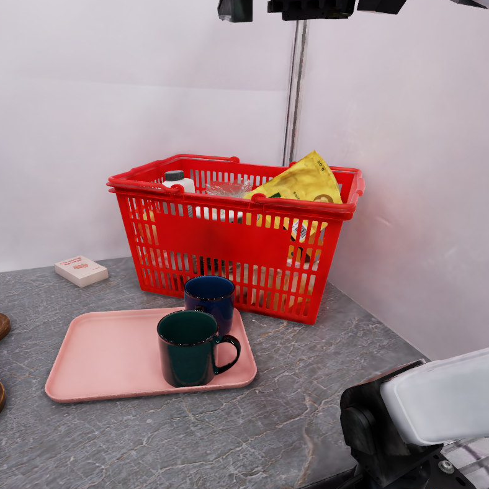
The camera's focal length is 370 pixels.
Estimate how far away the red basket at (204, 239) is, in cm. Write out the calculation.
True size ≈ 40.4 cm
Edges: (118, 203), (336, 247)
Size in the image = sqrt((336 - 118)^2 + (247 - 203)^2) = 222 px
Distance = focal length * true size / size in the image = 370 * 40.4 / 222 = 67.3 cm
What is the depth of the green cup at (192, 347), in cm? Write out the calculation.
True size ≈ 11.5 cm
Edges: (158, 351), (239, 342)
Size in the image = sqrt((239 - 158)^2 + (351 - 342)^2) = 81 px
Distance = focal length * true size / size in the image = 370 * 11.5 / 81 = 52.5 cm
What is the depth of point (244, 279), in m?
0.721
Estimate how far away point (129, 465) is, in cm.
43.9
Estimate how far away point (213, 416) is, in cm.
50.6
